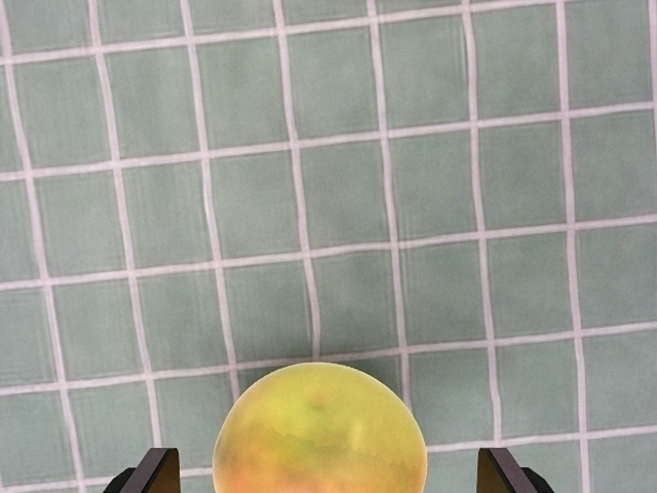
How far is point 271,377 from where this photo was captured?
16.8cm

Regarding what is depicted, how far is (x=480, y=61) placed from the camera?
0.626ft

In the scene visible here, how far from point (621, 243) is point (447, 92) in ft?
0.325

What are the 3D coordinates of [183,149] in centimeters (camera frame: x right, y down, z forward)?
(-6.2, -4.1, 19.6)

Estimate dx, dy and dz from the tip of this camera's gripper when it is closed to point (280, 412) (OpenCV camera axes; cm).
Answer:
(-1.6, -1.1, 1.3)

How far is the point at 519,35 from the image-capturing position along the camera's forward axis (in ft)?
0.624

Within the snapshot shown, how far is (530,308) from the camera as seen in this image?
20.0 centimetres

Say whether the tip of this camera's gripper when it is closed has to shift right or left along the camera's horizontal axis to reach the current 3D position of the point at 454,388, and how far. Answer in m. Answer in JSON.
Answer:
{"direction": "right", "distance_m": 0.056}

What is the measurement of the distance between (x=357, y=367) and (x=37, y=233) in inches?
5.95

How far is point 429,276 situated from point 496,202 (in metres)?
0.043

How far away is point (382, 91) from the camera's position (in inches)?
7.59

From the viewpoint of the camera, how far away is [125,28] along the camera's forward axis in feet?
0.624

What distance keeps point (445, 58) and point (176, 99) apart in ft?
0.373

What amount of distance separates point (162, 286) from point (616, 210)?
0.198 metres

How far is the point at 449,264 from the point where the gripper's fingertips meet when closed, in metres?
0.099

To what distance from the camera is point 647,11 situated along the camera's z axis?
0.190 metres

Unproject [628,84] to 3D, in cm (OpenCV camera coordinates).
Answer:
(12.6, -6.8, 19.2)

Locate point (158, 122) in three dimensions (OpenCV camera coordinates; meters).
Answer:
(-0.072, -0.052, 0.194)

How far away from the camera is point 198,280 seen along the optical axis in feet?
0.660

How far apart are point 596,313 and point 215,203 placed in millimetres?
173

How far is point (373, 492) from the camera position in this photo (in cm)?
13.9

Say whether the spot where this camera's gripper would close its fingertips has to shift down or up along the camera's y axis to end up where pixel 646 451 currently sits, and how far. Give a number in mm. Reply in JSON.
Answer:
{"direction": "down", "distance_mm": 27}
